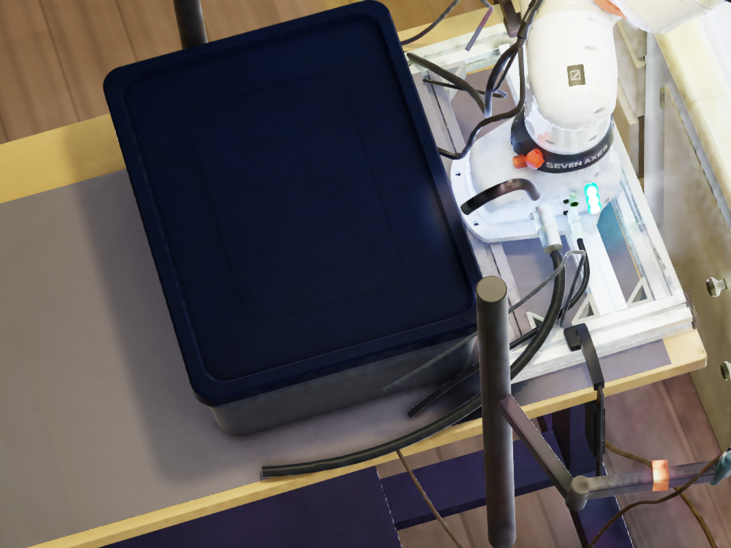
The range from the camera to the grey cord located at [574, 252] is 13.9 feet.
Of point [14, 516] and point [531, 544], the one sitting further away is point [531, 544].
The camera is separated from point [79, 11] by 19.3 feet.
From the lens, point [116, 397] is about 14.6 feet away.
Looking through the camera, point [560, 353] is about 14.5 feet away.
In camera coordinates, point [216, 479] has a depth of 14.4 feet.
The distance between the lens and point [666, 138] is 16.2 feet.
Between the grey cord located at [574, 252] and point [14, 516], the distance is 2.6 feet.
